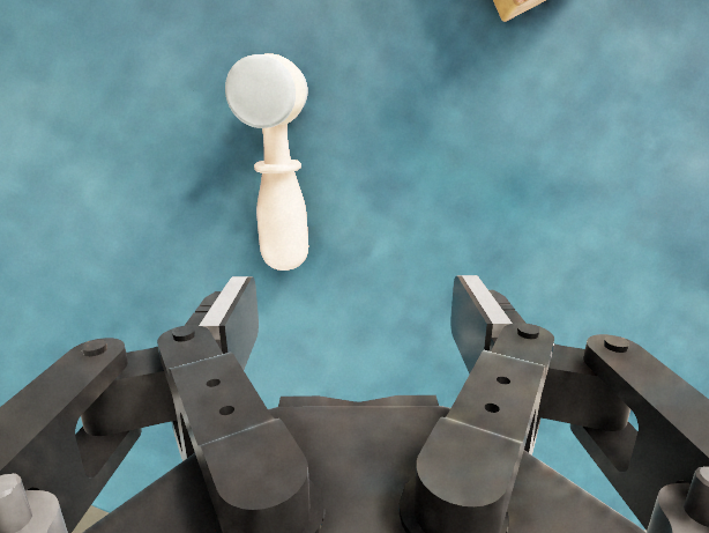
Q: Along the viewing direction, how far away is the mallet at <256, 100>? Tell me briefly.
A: Roughly 21.8 cm.
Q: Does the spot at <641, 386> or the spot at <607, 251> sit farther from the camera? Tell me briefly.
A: My answer is the spot at <607, 251>.
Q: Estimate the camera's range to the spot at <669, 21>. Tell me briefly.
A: That's 28.6 cm.
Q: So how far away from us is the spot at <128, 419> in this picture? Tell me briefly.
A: Approximately 10.6 cm.
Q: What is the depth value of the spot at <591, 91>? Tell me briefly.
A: The camera is 29.1 cm from the spot at <591, 91>.
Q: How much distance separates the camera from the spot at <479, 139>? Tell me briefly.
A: Maybe 29.3 cm.
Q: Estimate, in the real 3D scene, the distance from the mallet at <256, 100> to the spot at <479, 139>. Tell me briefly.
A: About 14.7 cm apart.
